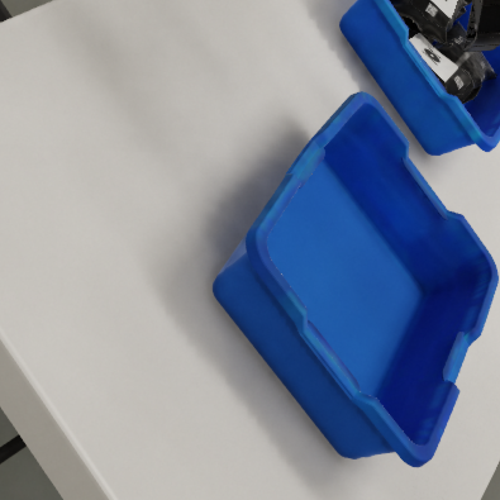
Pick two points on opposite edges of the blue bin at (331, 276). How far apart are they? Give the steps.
Real size ≈ 24.3 cm
Opposite edges: (282, 181), (455, 401)
Size in the image = √((455 - 282)² + (401 - 181)²) = 280 px
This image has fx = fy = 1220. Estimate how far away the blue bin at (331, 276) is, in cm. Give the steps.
Depth = focal length · real size / size in the image = 1220 · 24.3 / 280 = 105.9 cm
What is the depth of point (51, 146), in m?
0.926
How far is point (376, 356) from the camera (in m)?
1.125
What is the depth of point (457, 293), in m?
1.209
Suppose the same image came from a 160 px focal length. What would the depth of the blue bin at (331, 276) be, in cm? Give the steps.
Depth = focal length · real size / size in the image = 160 · 24.3 / 280 = 13.9 cm
